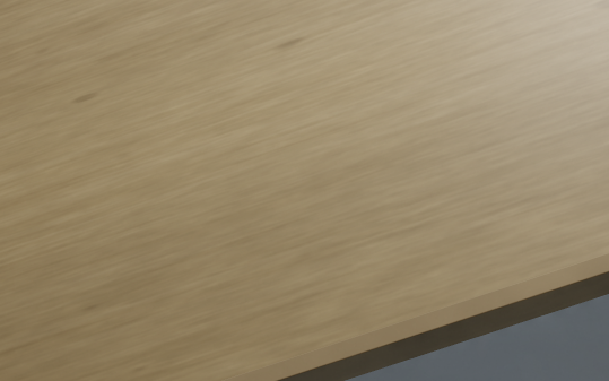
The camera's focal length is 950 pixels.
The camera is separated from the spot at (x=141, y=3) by 332 mm.
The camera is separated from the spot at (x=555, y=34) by 294 mm.
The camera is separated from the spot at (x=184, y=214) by 298 mm.
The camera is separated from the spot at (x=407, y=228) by 280 mm.
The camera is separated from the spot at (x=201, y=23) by 324 mm.
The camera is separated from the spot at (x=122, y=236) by 300 mm.
